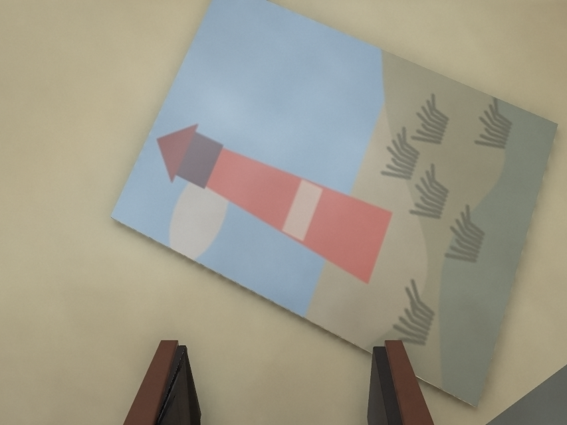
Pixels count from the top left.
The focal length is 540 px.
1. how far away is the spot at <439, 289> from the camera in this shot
About 17.1 cm.
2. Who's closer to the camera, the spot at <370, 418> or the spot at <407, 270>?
The spot at <370, 418>.
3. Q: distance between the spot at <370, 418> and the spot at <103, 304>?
About 9.1 cm.
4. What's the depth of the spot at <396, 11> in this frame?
About 20.7 cm.
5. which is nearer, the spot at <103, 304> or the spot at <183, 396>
The spot at <183, 396>.
